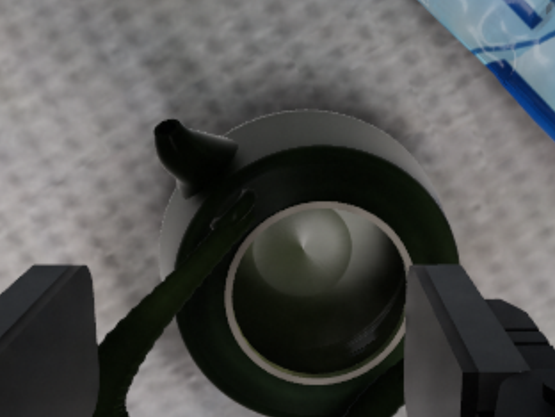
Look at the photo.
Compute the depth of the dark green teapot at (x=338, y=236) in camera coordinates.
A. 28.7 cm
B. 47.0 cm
A.
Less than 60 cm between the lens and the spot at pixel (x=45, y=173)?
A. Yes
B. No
A.
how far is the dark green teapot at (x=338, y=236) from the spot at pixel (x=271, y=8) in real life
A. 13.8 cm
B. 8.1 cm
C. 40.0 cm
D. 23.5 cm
B.
